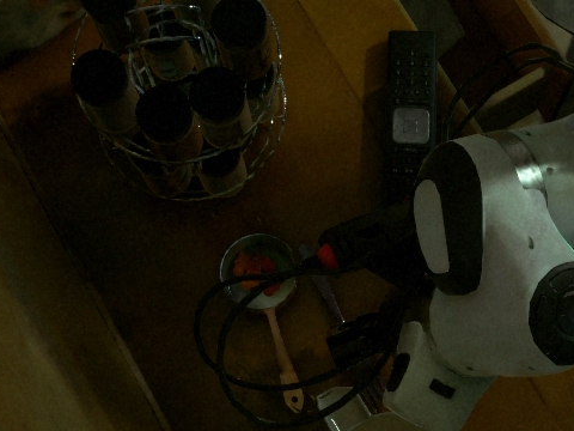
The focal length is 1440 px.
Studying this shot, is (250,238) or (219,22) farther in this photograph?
(250,238)

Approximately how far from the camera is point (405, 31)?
53.52 inches

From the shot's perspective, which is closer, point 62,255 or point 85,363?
point 85,363

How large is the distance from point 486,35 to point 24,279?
0.775 m

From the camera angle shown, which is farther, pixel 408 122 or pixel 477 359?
pixel 408 122

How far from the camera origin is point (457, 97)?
121.3 cm

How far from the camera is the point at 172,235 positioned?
53.21 inches

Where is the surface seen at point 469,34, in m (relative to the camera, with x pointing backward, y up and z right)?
(-1.643, 0.208, 0.209)

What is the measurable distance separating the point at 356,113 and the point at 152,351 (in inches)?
11.67

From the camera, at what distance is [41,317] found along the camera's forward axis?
1021 mm

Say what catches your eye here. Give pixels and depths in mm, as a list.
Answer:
- wire spice rack (286, 114): 1352 mm
- metal fork (327, 292): 1324 mm

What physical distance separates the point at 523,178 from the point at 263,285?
219 millimetres

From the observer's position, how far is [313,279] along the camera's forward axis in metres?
1.331

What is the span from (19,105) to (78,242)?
0.148 metres

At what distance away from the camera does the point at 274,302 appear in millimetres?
1331

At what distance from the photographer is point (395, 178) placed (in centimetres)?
132.6

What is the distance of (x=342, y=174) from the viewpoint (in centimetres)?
135.7

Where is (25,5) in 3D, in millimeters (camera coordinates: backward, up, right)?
(-1285, 187, -233)
